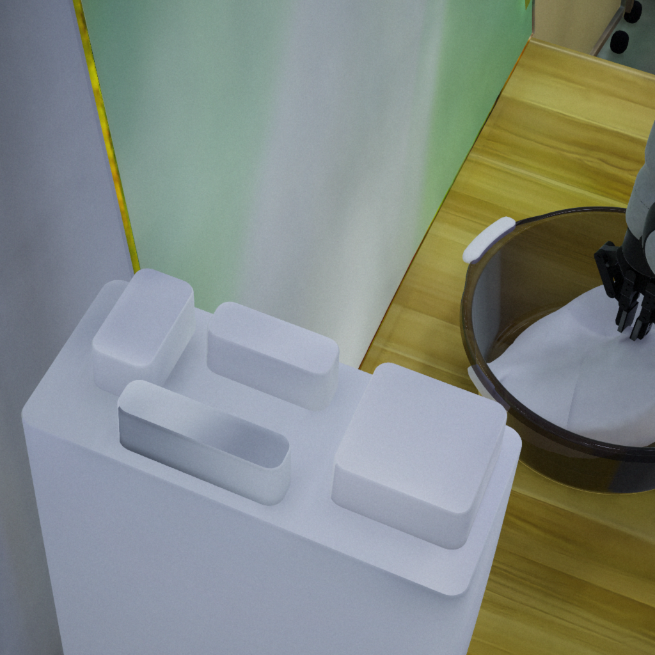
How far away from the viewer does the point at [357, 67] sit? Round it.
The camera is separated from the point at [357, 67] by 5 ft.

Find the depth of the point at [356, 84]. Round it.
The point at [356, 84] lies at roughly 5 ft from the camera.

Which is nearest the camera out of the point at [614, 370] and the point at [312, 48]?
When the point at [614, 370] and the point at [312, 48] are compared by distance to the camera, the closer is the point at [312, 48].

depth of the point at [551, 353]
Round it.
The estimated depth of the point at [551, 353] from the camera is 6 ft.

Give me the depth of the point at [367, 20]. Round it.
The range from the camera to the point at [367, 20] is 5 ft.

